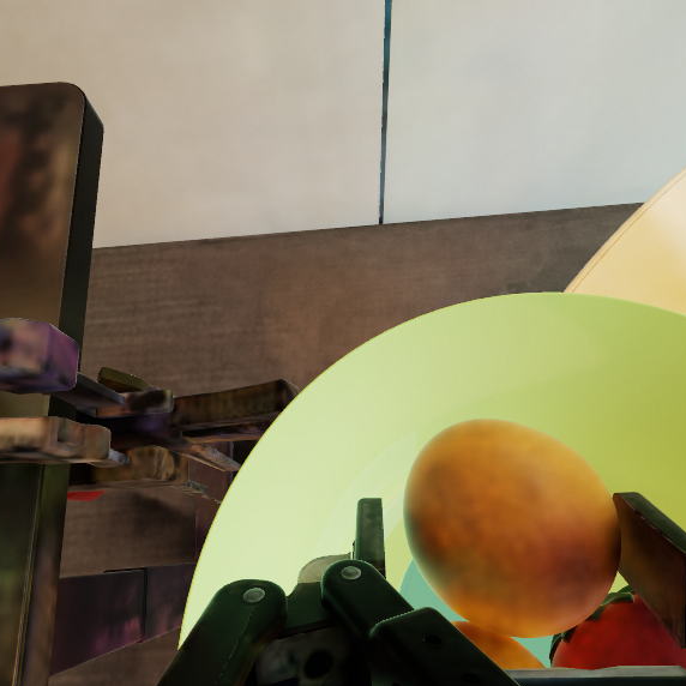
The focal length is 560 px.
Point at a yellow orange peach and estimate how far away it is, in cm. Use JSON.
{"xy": [530, 510], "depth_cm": 13.2}
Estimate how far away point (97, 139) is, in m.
0.315
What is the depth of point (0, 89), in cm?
30.8
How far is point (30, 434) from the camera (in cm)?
20.2
